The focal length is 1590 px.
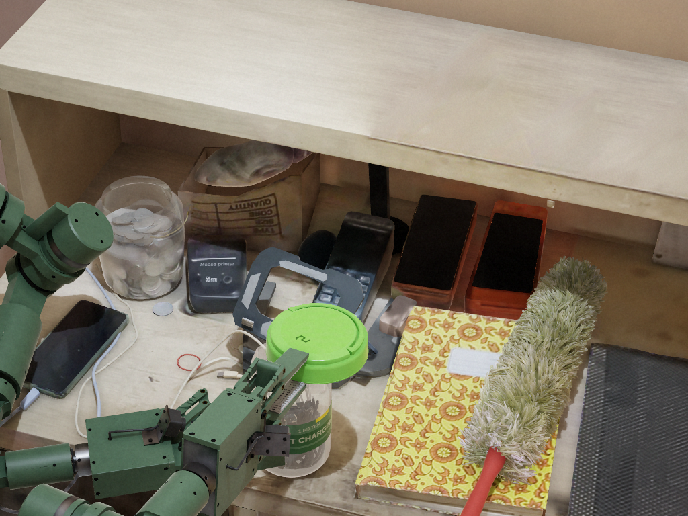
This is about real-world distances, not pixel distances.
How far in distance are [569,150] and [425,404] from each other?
1.144 ft

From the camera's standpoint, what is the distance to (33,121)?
82.00 inches

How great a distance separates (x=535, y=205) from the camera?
7.253 ft

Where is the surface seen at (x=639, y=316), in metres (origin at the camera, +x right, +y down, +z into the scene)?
(0.388, 0.076, 2.083)

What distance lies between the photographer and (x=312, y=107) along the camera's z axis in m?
1.907

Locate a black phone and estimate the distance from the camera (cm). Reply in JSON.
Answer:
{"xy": [65, 354], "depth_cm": 200.0}

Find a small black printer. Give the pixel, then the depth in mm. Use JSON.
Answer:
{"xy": [212, 277], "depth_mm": 2083}

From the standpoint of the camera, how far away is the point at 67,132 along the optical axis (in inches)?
86.31

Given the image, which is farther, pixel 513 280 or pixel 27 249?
pixel 513 280

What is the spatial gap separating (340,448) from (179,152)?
0.654 m

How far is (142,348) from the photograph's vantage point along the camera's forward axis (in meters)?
2.026

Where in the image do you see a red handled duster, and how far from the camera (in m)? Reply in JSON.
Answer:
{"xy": [567, 313], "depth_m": 1.942}

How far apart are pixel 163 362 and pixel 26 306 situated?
0.618 ft

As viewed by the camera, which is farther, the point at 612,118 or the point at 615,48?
the point at 615,48

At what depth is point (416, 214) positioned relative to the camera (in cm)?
216.6

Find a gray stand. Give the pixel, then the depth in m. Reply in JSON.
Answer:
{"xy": [259, 324], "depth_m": 1.977}

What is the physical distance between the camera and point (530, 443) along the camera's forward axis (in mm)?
1802

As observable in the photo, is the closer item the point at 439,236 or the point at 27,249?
the point at 27,249

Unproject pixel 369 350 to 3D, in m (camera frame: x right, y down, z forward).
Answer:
(0.032, 0.116, 1.997)

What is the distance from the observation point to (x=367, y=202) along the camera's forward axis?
7.456 feet

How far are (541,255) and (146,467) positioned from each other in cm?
62.4

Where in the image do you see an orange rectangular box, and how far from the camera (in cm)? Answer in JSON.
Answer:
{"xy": [443, 244], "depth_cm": 212.1}
